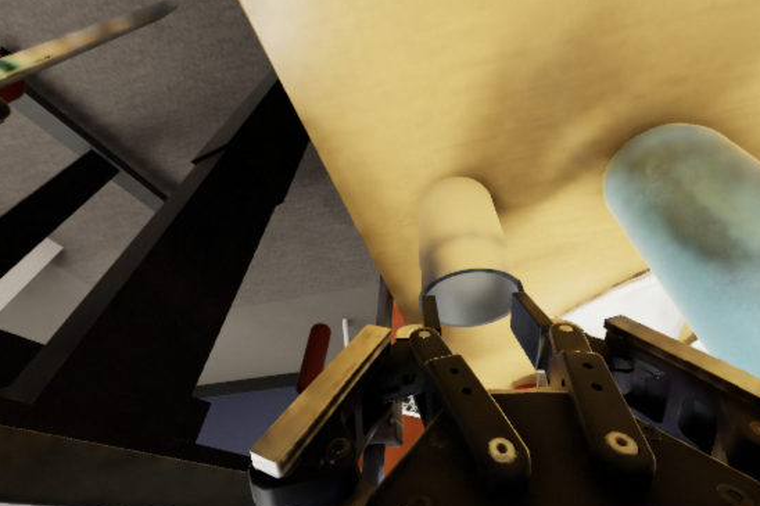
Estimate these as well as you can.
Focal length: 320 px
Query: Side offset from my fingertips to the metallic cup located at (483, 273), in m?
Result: 0.015 right
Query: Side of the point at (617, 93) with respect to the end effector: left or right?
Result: right
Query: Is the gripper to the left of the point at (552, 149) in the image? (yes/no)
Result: Yes
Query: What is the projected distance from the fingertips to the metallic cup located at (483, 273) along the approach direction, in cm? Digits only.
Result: 4.5
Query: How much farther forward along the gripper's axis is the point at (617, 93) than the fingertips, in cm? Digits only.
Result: 3.8
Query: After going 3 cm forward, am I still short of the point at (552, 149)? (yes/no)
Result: Yes
